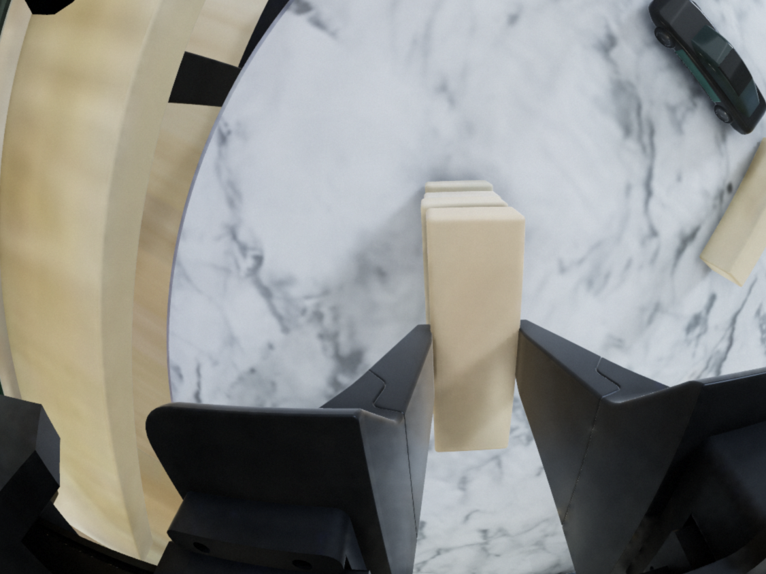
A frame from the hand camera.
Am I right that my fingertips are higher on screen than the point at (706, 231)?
no
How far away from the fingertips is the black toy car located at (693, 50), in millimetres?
149
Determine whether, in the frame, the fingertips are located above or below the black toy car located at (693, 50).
below
